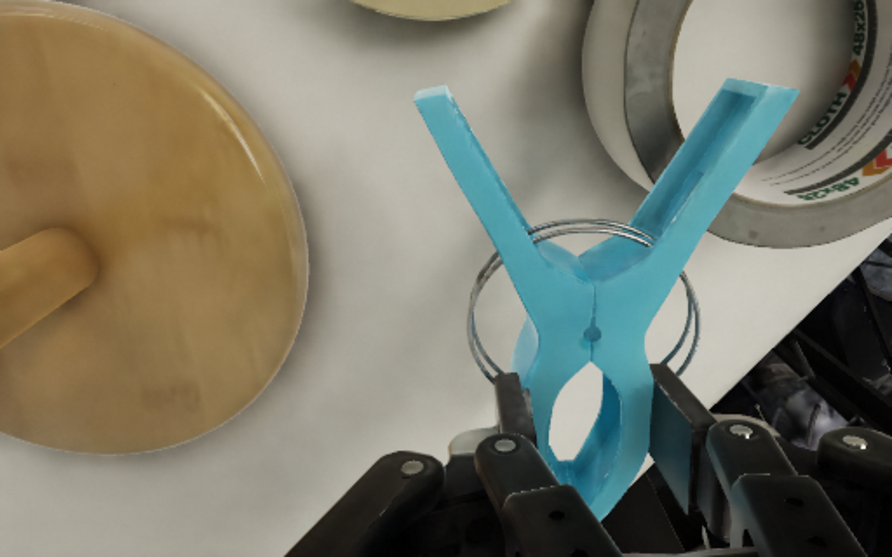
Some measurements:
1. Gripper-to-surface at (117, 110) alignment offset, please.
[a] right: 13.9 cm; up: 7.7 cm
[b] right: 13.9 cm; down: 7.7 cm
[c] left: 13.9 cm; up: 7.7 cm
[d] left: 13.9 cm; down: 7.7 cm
c
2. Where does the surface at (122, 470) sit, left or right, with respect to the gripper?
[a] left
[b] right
a
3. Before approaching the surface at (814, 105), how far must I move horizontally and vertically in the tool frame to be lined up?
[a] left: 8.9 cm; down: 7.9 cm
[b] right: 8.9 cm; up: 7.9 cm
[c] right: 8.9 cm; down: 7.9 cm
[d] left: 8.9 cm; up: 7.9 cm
b
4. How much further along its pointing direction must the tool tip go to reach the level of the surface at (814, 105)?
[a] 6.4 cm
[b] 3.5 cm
a
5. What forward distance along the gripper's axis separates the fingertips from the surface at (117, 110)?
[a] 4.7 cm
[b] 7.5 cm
a
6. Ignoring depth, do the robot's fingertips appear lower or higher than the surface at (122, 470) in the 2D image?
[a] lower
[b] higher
b
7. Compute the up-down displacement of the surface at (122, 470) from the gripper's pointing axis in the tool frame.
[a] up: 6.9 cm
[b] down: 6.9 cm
b
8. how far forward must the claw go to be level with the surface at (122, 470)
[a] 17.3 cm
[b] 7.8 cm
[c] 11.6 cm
b
